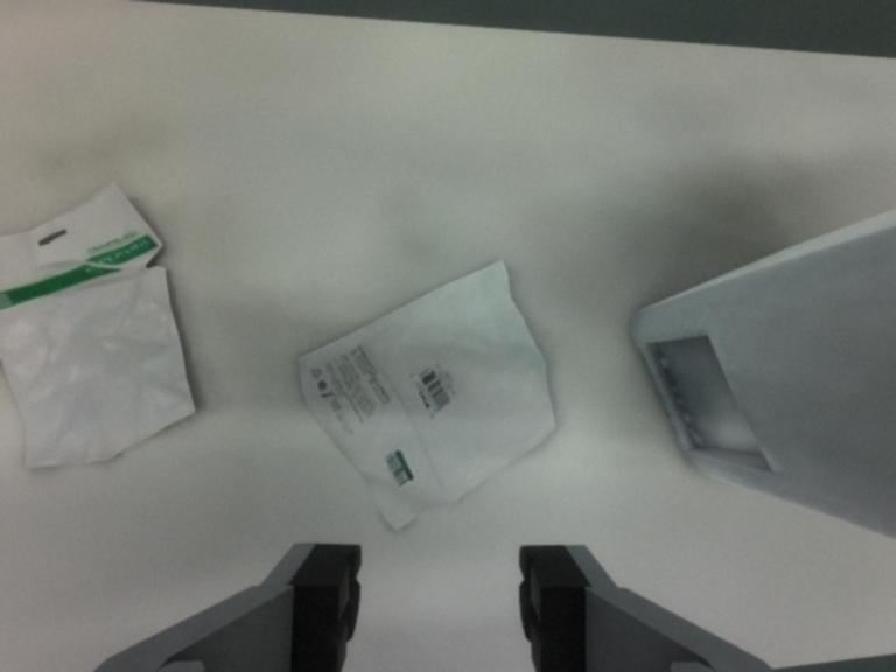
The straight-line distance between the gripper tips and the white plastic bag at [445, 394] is 20 cm.
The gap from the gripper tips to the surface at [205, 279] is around 30 cm.
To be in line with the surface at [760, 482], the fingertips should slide 22 cm to the right.
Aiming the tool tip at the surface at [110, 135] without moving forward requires 28 cm to the left and 24 cm up.
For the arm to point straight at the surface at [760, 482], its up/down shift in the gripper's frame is 4 cm down.
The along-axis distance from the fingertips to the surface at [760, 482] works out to 16 cm.
